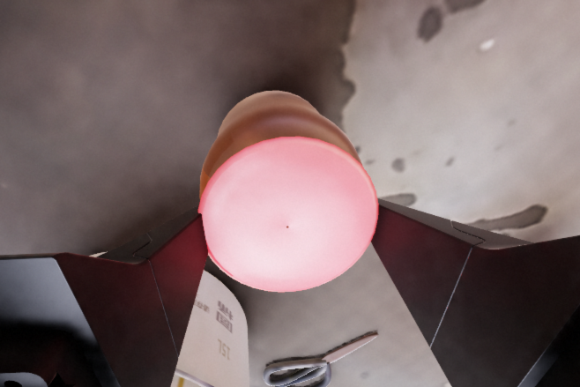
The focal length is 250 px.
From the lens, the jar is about 9 centimeters away.
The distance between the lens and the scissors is 35 centimeters.
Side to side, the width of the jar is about 8 centimeters.
